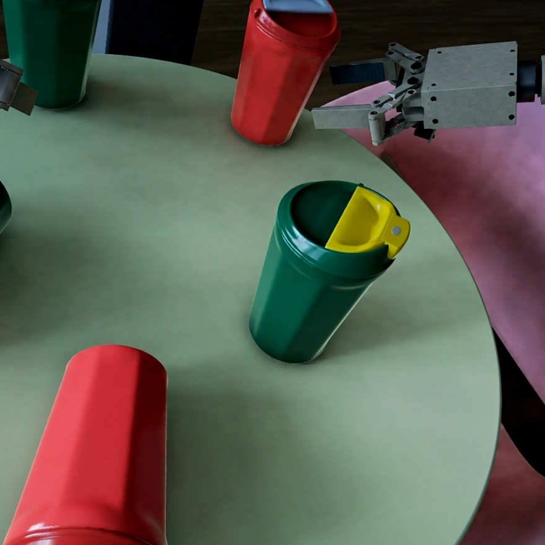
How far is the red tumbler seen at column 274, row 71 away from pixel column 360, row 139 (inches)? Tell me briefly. Close to 12 in.
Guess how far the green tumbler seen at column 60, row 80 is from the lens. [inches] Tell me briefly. The green tumbler seen at column 60, row 80 sits about 24 in away.
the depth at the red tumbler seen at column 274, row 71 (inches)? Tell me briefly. The red tumbler seen at column 274, row 71 sits about 25 in away.
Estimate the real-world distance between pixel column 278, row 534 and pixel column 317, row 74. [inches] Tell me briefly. It's about 16 in.
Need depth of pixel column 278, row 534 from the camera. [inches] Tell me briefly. Depth: 18 in.
